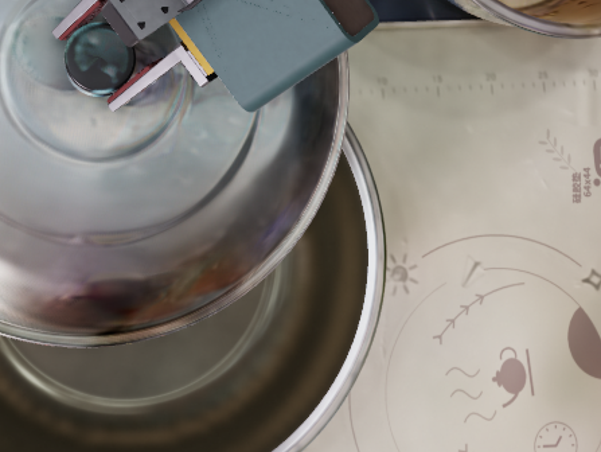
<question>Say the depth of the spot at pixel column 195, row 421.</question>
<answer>Roughly 71.3 centimeters.</answer>
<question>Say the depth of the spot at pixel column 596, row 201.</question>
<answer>Roughly 82.3 centimeters.</answer>
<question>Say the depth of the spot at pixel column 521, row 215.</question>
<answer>Roughly 80.4 centimeters.</answer>
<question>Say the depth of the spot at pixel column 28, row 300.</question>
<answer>Roughly 55.5 centimeters.</answer>
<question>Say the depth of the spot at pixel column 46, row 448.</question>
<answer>Roughly 65.6 centimeters.</answer>
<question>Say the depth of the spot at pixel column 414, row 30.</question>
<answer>Roughly 78.5 centimeters.</answer>
